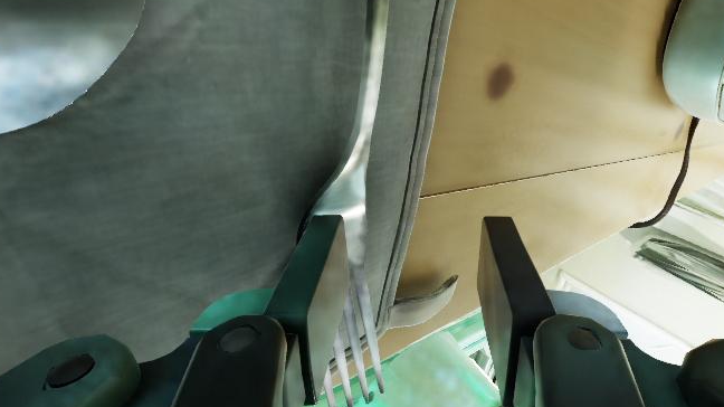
Input: To point the jaws dead-on at the fork near <352, 198>, how much should they move horizontally and vertically in the gripper's own frame?
Output: 1.6 cm to the left, 1.1 cm up.
Input: Where is the point at <318, 44> left-right relative to the gripper fingers, and how far?
(a) 2.0 cm to the right (b) 2.0 cm to the left
Output: b
Input: wrist camera vertical offset from the tool axis to the point at <485, 149>
Output: 0.5 cm up.
Input: Looking at the image, how far left or right of the fingertips is the point at <485, 149>?
(a) 3.1 cm to the right (b) 3.1 cm to the left
Output: a
Input: If the end effector should aim straight at the point at <658, 64>, what in-plane move is needed?
(a) 17.2 cm to the right, 2.6 cm down (b) 17.2 cm to the left, 2.6 cm up (c) 17.2 cm to the right, 2.6 cm up (d) 17.2 cm to the left, 2.6 cm down
Output: c
Input: up or down in the picture so the gripper points at the point at <318, 44>
(a) down (b) up
Output: b
